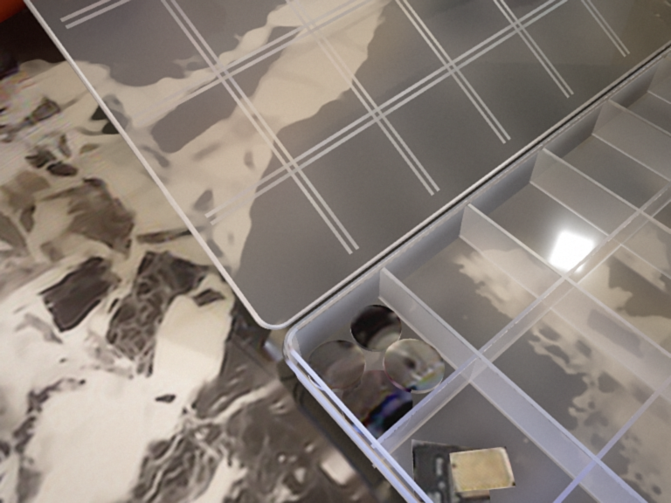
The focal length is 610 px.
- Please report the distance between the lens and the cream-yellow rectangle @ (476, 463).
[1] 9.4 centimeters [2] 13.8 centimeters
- 2
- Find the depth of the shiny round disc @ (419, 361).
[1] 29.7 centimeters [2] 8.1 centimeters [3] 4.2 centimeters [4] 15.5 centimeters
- 4
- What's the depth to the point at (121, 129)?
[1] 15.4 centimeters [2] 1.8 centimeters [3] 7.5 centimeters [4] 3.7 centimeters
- 1
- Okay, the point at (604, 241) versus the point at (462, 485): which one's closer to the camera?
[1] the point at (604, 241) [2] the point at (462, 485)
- 2
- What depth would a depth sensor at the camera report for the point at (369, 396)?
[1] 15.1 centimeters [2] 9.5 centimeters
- 1
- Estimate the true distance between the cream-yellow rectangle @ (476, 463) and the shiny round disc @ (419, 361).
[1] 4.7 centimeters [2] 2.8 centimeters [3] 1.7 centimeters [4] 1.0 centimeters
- 2
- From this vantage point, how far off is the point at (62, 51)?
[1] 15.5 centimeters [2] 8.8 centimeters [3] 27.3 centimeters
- 1
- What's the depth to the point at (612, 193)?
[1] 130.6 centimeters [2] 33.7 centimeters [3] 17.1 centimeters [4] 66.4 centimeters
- 3
